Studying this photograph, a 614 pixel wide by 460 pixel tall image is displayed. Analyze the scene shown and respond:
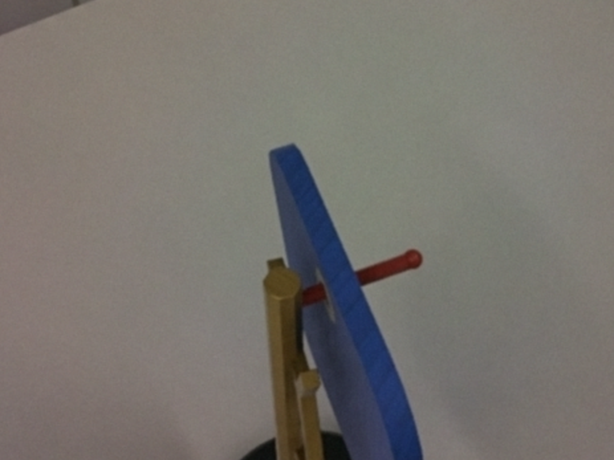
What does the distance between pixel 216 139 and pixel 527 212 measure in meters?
0.15

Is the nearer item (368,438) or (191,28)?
(368,438)

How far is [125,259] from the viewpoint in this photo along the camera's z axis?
0.42 meters

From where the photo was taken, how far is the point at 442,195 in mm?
443

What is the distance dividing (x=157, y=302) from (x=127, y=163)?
77 millimetres

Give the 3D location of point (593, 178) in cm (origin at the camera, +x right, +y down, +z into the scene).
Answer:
(13.0, -2.3, 44.8)

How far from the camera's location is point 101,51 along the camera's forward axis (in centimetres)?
49.9

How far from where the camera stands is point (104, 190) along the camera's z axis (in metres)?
0.45

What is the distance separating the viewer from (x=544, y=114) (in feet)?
1.55

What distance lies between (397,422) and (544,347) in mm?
215

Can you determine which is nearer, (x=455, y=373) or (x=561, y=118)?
(x=455, y=373)

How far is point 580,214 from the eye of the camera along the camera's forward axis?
1.430 ft

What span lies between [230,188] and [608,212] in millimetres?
168

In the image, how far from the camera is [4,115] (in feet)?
1.55

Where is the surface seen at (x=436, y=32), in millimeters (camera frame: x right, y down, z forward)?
(66, -101, 505)

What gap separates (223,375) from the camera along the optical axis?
15.40 inches

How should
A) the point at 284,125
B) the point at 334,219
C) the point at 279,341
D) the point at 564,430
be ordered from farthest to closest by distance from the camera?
the point at 284,125
the point at 334,219
the point at 564,430
the point at 279,341
